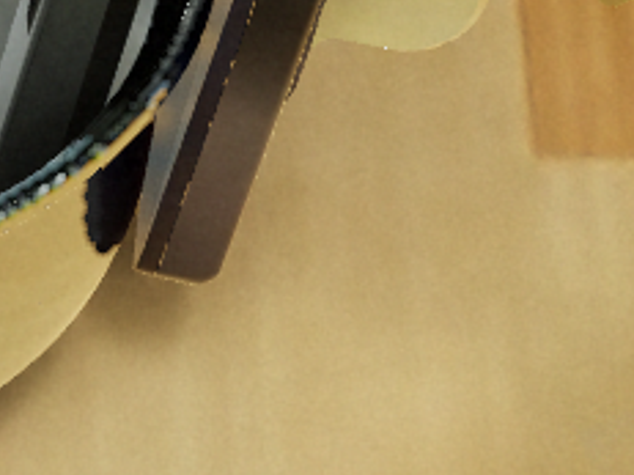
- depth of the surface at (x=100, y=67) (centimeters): 39.8
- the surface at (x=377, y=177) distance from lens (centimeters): 43.9
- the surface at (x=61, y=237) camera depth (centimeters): 39.7
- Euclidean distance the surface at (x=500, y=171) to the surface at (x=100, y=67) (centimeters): 5.4
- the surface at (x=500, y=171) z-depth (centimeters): 44.0
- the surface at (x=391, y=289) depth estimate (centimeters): 42.7
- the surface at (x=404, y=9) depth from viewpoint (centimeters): 39.7
